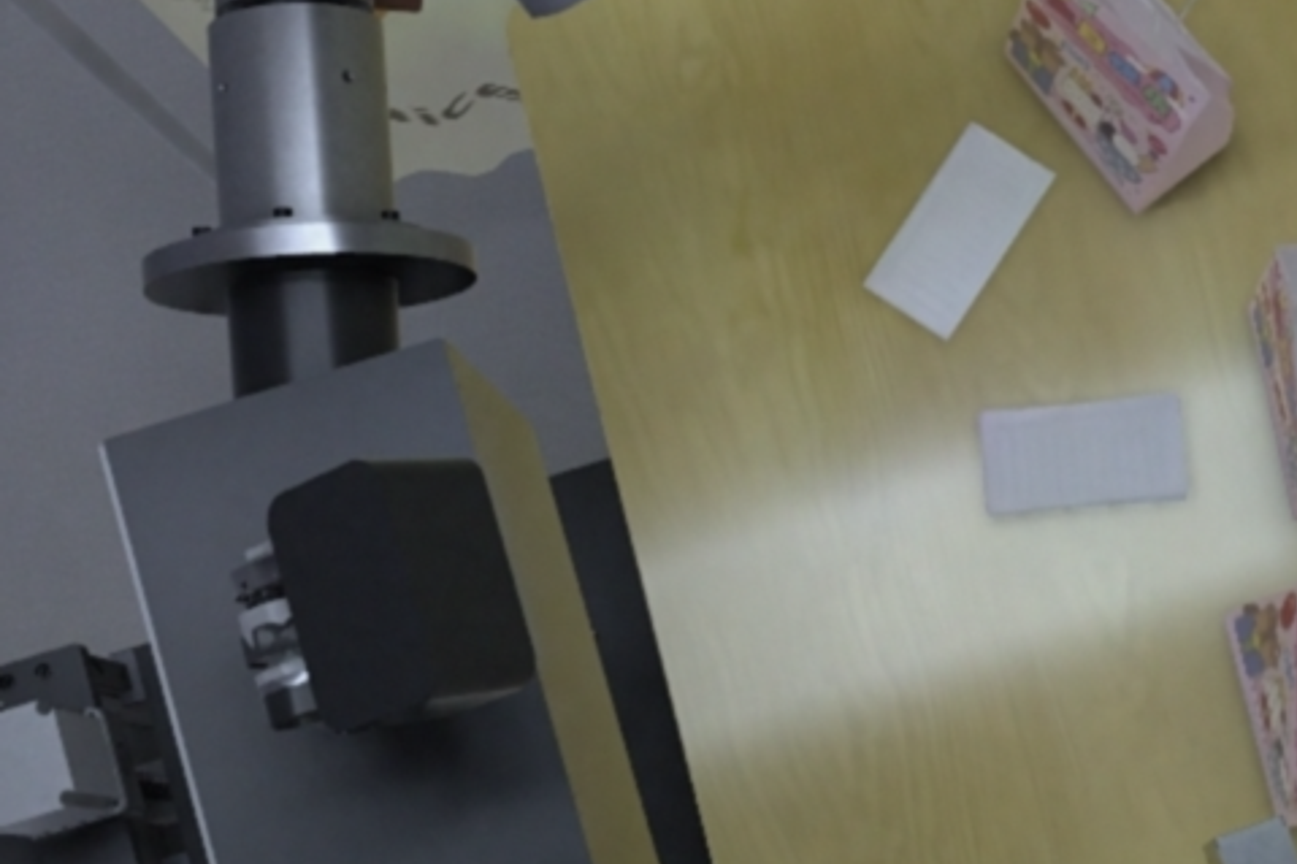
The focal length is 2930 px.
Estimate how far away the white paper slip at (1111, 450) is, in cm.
200.7
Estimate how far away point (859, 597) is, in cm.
200.2
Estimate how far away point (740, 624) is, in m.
2.004
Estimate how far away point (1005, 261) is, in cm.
202.4
